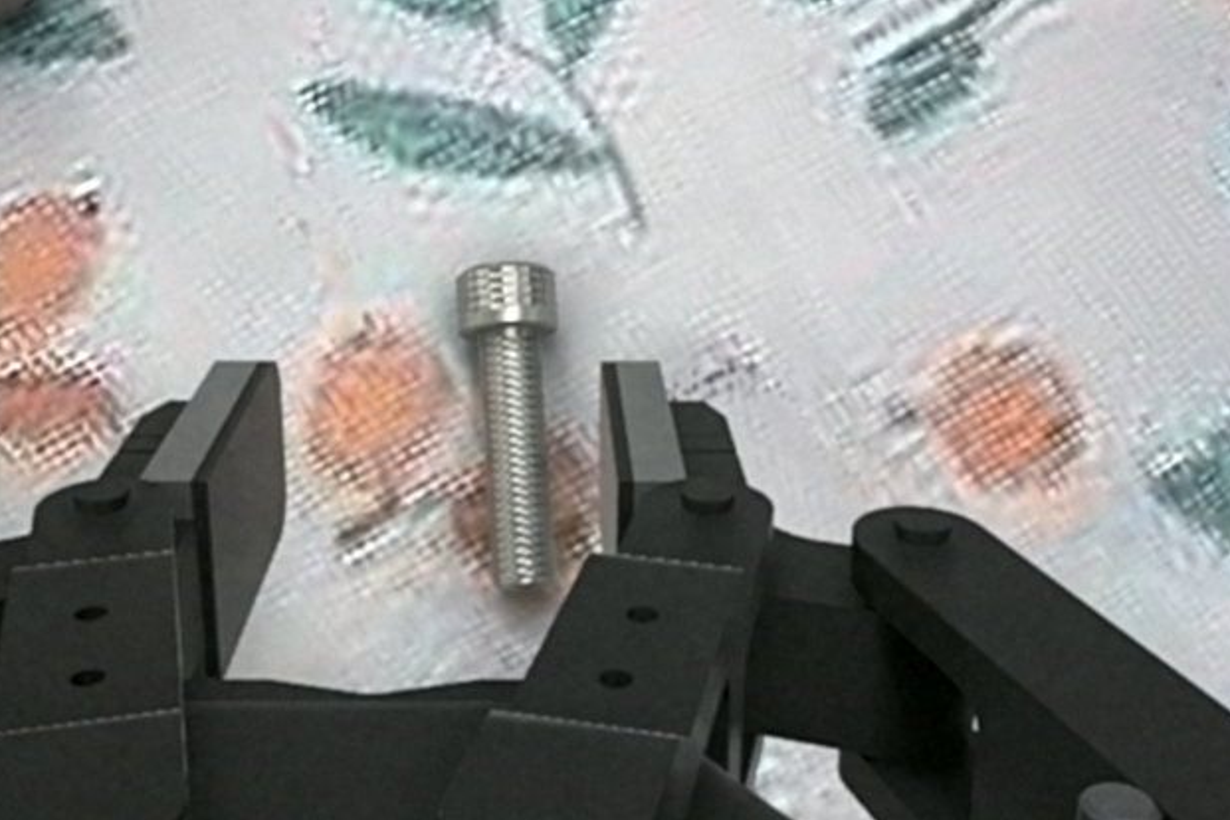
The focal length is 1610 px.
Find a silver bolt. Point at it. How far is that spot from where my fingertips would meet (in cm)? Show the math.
Where the fingertips would meet: pixel (437, 456), depth ≈ 18.6 cm
Silver bolt: pixel (512, 323), depth ≈ 24.5 cm
Ahead = object depth − fingertip depth = 24.5 − 18.6 = 5.9 cm
Right of the fingertips ≈ 0.7 cm
Down from the fingertips ≈ -1.4 cm
Total distance = √(ahead² + right² + down²) = √(5.9² + 0.7² + (-1.4)²) = 6.1 cm
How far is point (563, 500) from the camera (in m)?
0.25
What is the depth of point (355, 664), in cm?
24.5
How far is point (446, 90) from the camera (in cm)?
27.3
